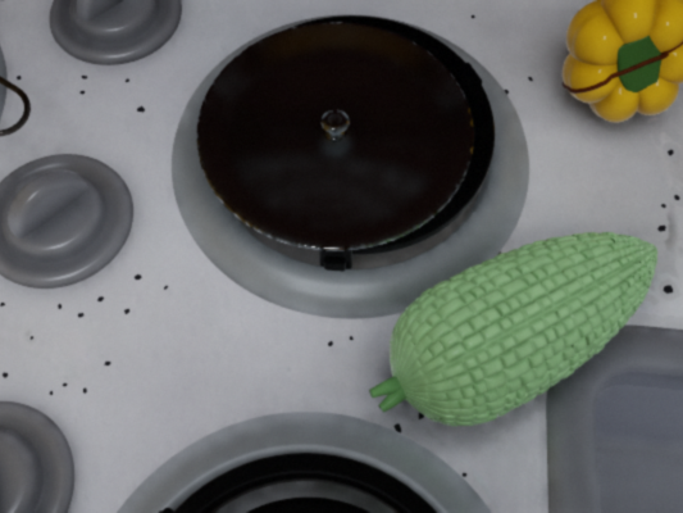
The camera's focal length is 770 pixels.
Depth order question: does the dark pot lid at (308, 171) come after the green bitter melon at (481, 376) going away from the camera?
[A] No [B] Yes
B
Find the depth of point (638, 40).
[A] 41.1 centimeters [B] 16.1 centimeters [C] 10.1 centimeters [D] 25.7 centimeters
D
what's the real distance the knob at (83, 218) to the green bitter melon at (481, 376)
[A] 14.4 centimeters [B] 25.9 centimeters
A
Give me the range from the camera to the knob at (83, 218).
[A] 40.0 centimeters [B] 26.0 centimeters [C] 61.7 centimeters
B
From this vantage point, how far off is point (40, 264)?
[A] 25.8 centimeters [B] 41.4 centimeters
A
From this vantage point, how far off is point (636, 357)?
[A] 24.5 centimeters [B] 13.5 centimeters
A
